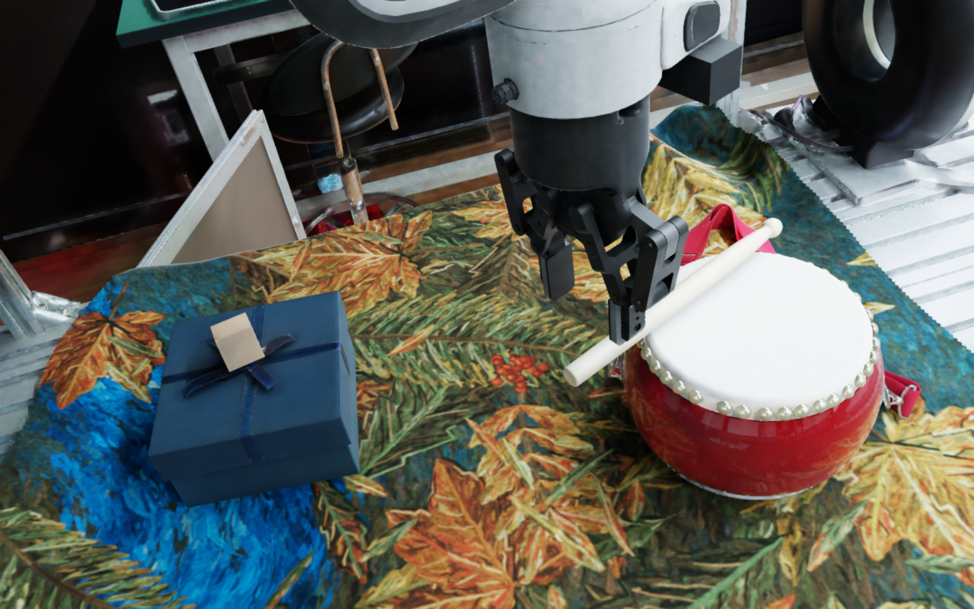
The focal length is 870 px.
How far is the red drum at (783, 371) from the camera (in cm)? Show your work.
Actual size ≈ 17.8 cm
Edge pixels: (664, 462), (866, 308)
Apparent size = √((866 - 664)² + (462 - 308)²) = 254 px
Depth = focal length × actual size / apparent size = 870 × 17.8 / 254 = 61.0 cm
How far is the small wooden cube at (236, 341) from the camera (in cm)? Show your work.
Actual size ≈ 4.2 cm
Edge pixels: (227, 319), (246, 364)
Apparent size = √((246 - 227)² + (364 - 319)²) = 49 px
Depth = focal length × actual size / apparent size = 870 × 4.2 / 49 = 74.6 cm
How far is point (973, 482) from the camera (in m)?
0.624
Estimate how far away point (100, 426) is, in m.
0.772
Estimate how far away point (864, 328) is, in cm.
59.6
